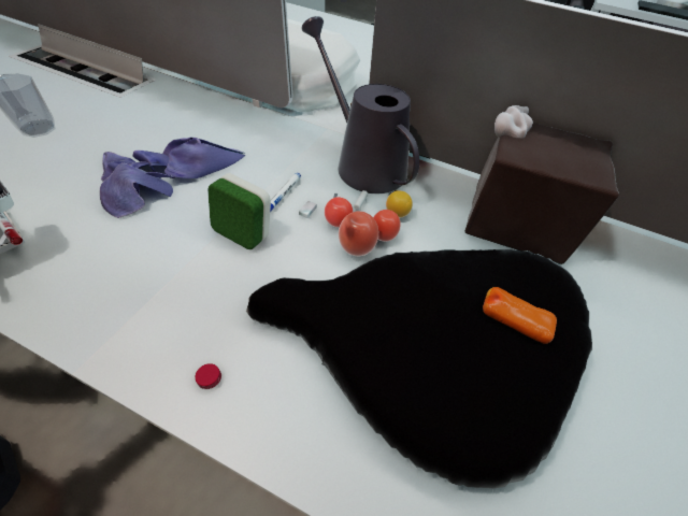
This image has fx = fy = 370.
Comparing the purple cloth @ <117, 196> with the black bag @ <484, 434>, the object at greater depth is the purple cloth.
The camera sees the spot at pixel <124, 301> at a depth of 22.7 in.
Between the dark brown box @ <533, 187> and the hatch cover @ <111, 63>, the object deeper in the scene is the hatch cover.
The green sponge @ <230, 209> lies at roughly 24.3 in from the camera.
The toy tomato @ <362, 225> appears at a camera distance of 23.5 in.
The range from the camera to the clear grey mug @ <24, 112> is 30.7 in.
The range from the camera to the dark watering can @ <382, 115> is 25.6 in.
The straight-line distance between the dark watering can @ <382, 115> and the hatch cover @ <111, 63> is 32.7 in.
